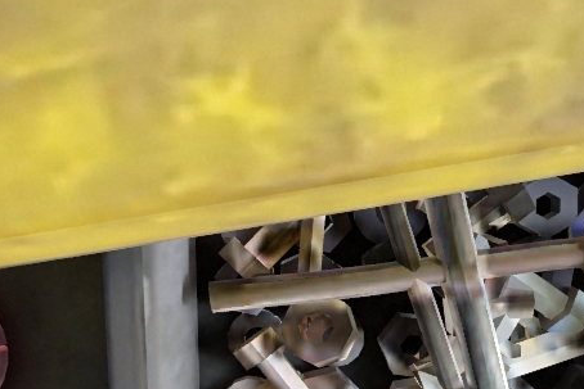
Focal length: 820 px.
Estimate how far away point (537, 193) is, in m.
0.21
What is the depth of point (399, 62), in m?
0.10
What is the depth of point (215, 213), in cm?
12.2
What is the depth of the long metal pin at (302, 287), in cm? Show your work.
Physical size ≈ 5.9 cm
Edges: (209, 298), (446, 271)
Size in the image = sqrt((446 - 209)^2 + (298 - 271)^2) = 239 px
Depth = focal length * physical size / size in the image = 820 * 5.9 / 239 = 20.2 cm
